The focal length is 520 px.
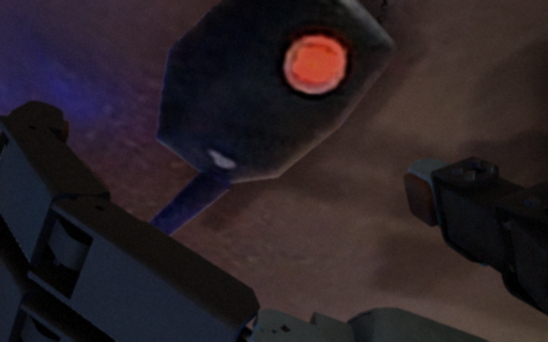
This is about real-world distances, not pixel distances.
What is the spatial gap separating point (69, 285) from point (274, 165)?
0.412ft

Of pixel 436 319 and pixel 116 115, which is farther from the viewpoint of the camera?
pixel 436 319

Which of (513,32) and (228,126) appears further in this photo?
(513,32)

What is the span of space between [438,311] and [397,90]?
18.9cm

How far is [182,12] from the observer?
0.225m

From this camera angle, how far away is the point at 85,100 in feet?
0.835

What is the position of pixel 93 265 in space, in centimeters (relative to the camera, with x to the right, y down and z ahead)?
(-4.0, 2.1, 11.6)

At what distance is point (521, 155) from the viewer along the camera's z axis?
276 millimetres

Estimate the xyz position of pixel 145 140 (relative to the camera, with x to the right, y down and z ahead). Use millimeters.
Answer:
(-66, -16, 270)

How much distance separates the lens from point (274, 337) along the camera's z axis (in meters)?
0.105

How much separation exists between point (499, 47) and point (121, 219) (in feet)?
0.620

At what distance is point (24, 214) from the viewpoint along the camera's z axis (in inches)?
5.19

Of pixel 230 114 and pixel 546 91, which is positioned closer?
pixel 230 114

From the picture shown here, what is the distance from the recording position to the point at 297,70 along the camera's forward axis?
193mm

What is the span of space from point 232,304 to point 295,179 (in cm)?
18.0

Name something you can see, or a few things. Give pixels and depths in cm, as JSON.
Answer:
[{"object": "dark gadget", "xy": [273, 55], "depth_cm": 18.9}]

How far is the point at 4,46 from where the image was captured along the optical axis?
0.774 feet

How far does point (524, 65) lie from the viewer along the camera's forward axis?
24.1 centimetres
